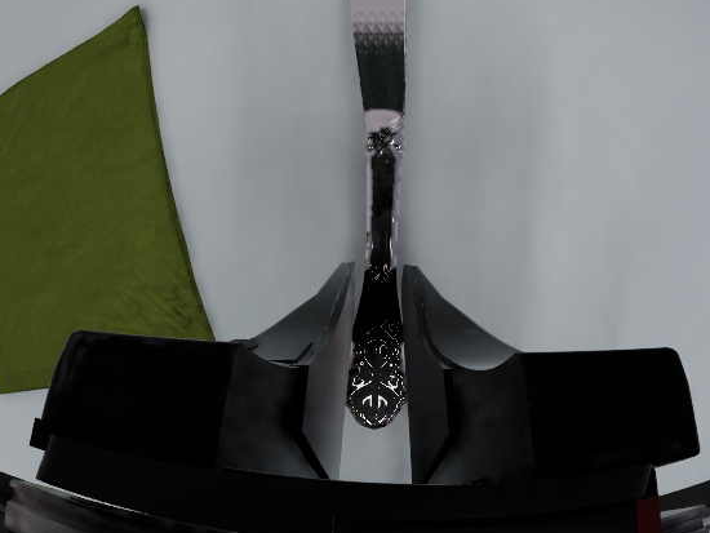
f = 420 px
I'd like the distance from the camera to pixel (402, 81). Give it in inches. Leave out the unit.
5.3
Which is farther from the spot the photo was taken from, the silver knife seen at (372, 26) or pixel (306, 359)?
silver knife seen at (372, 26)
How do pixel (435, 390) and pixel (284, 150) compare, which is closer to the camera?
pixel (435, 390)
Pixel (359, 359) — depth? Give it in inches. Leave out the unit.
5.7
